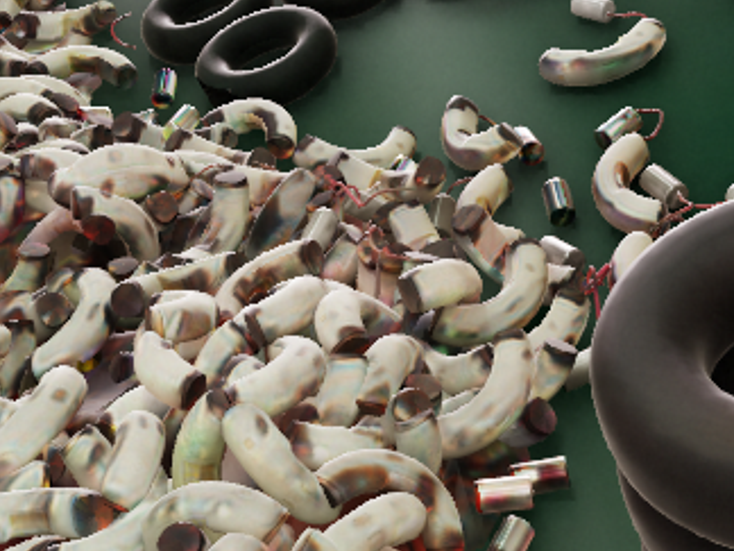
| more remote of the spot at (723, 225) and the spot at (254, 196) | the spot at (254, 196) |
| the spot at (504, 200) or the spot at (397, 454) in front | the spot at (397, 454) |
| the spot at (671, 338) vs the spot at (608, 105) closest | the spot at (671, 338) |
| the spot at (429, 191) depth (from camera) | 0.585 m |
